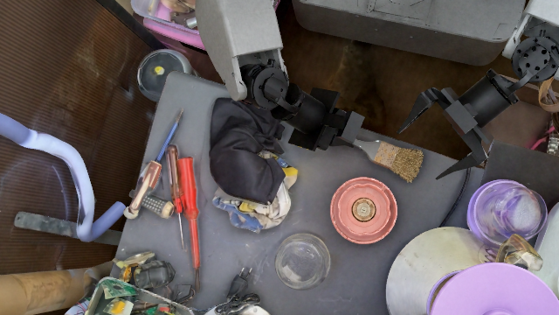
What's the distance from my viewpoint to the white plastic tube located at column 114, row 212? approx. 1.393 m
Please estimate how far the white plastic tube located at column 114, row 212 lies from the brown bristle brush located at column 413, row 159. approx. 0.671 m
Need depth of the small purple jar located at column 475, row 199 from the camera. approx. 1.006 m
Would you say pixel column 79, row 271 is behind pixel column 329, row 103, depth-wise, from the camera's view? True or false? true
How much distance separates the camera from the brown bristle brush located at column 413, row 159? approx. 1.077 m
